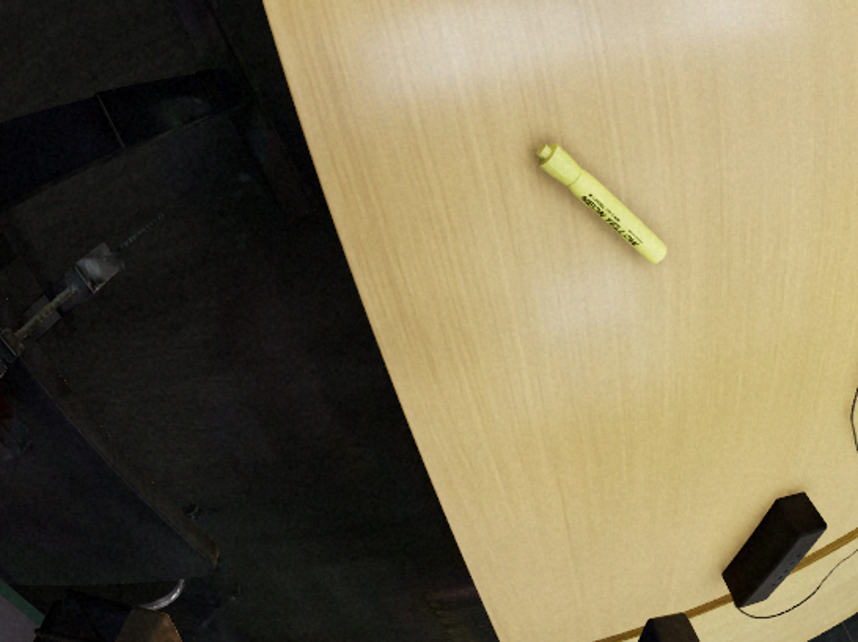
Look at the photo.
tool tip to the yellow marker at pixel (616,214), distance please
1: 537 millimeters
2: 284 millimeters
Answer: 2: 284 millimeters
Checking alignment with the spot at pixel (47,308): does the arm go left or right?
1: right
2: left
Answer: 2: left
You're looking through the wrist camera. How would you move to aim straight at the spot at pixel (596,240)?
1: right 123 millimeters / up 30 millimeters
2: left 123 millimeters / down 30 millimeters
3: left 123 millimeters / up 30 millimeters
4: right 123 millimeters / down 30 millimeters
Answer: 1: right 123 millimeters / up 30 millimeters
Measure how far the spot at pixel (480,399) is from the gripper's fingertips.
1: 489 millimeters
2: 316 millimeters
3: 204 millimeters
Answer: 2: 316 millimeters
how far forward must the claw go to be level with the spot at pixel (47,308)
1: 430 millimeters
2: 235 millimeters
3: 786 millimeters
4: 129 millimeters
Answer: 4: 129 millimeters
So how far away from us is the spot at pixel (596,240) in this picture?
1: 65 millimeters
2: 338 millimeters
3: 112 millimeters
4: 195 millimeters
Answer: 2: 338 millimeters
Looking at the wrist camera feed, what's the up/down separation between the spot at pixel (47,308) and the gripper's pointing line?
1: down 22 millimeters
2: up 22 millimeters
Answer: 2: up 22 millimeters
